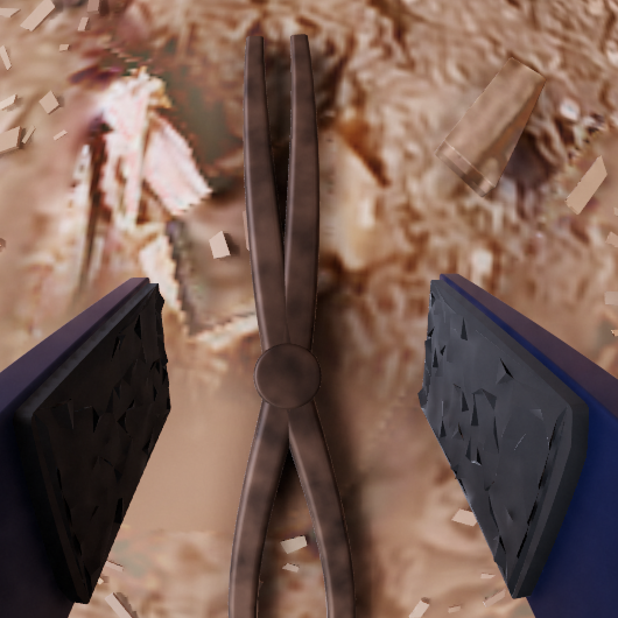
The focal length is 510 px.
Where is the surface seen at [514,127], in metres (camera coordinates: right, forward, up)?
(0.056, 0.123, 0.048)

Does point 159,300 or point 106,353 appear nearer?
point 106,353

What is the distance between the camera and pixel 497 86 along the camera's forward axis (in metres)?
0.124

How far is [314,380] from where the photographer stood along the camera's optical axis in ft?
0.383

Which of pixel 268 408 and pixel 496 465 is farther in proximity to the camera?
pixel 268 408

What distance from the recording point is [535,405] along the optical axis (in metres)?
0.048

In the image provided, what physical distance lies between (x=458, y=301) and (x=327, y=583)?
0.273 feet

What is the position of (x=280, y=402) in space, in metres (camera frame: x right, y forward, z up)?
(-0.007, 0.116, -0.022)

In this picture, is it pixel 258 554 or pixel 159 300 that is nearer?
pixel 159 300

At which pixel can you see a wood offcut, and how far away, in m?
(464, 151), 0.122 m

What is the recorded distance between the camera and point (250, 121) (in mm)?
121

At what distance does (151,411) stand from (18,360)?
0.105ft

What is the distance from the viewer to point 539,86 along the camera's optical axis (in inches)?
4.90

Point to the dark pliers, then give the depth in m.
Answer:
[289, 288], 0.118 m

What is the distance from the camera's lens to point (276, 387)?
116 mm

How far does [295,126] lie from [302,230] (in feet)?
0.089

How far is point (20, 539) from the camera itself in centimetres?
3.8

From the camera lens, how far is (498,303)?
0.071 m

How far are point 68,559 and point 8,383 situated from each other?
0.76 inches
